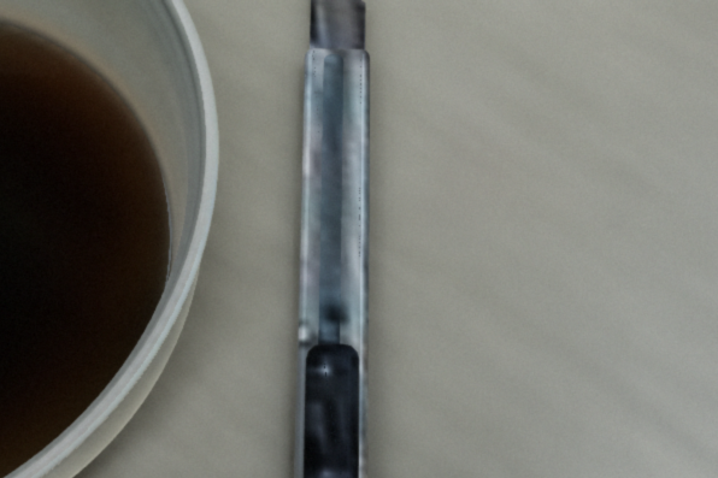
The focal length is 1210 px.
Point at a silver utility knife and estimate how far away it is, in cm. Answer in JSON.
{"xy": [335, 423], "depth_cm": 21.3}
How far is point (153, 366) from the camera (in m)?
0.182
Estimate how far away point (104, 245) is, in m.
0.209
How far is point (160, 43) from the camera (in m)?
0.188
